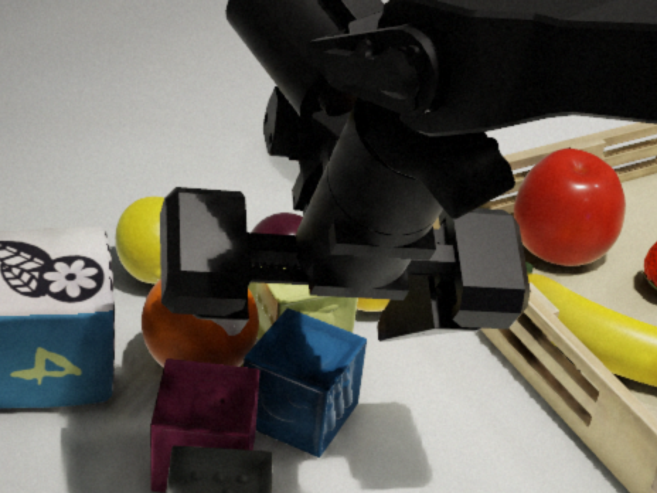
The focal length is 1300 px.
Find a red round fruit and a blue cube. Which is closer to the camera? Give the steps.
Red round fruit: pixel (571, 208), depth ~ 88.0 cm
Blue cube: pixel (306, 349), depth ~ 75.8 cm
Compare the depths: 75.8 < 88.0
Closer: blue cube
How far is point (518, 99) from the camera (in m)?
0.48
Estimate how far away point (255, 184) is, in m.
0.98
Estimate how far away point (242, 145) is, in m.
1.02
